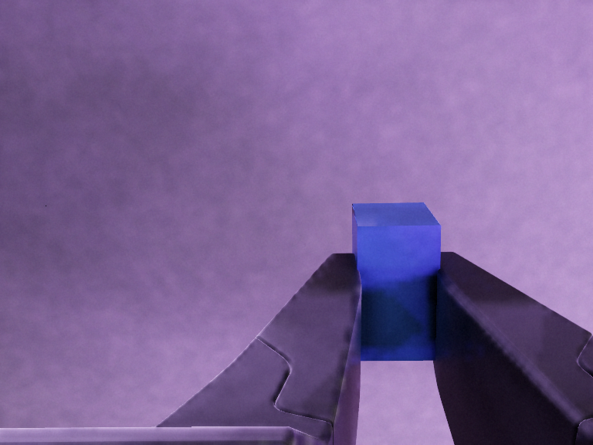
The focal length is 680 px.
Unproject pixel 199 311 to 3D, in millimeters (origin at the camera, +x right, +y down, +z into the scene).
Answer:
(-29, 26, 200)

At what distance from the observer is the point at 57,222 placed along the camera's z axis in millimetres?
188

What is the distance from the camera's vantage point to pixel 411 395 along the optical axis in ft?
0.706

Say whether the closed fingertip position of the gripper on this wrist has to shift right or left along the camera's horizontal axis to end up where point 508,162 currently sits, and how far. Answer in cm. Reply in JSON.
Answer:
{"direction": "right", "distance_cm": 4.5}

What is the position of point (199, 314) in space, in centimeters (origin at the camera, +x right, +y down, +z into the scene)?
(-2.9, 2.7, 20.0)

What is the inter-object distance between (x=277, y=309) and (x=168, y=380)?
1.61 inches

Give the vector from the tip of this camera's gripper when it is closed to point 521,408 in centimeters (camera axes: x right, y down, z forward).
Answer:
(0.9, 0.9, -4.1)

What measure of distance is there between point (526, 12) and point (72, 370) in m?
0.163

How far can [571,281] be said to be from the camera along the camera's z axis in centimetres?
20.4

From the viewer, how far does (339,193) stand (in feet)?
0.623

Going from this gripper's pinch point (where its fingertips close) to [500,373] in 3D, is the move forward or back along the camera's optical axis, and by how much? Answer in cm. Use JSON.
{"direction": "back", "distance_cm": 3.6}

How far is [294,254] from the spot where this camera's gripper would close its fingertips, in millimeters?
86

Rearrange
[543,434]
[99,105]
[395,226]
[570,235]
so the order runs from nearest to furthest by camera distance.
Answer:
[543,434]
[395,226]
[99,105]
[570,235]

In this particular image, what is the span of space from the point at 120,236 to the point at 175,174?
0.95 inches

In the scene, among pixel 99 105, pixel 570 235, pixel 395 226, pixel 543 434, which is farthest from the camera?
pixel 570 235

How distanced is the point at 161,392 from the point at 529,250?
119 millimetres

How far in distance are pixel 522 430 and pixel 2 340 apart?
0.170 metres

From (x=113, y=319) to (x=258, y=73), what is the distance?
83mm

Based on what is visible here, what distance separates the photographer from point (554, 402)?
63 mm

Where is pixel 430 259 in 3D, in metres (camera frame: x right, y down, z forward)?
(0.019, 0.005, 0.098)

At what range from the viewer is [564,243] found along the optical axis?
7.86 inches

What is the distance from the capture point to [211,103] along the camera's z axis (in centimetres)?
17.9

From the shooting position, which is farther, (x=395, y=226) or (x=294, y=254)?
(x=294, y=254)

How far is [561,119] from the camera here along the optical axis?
18.6 cm

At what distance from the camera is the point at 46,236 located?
189 millimetres

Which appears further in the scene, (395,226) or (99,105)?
(99,105)

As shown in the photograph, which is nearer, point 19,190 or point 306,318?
point 306,318
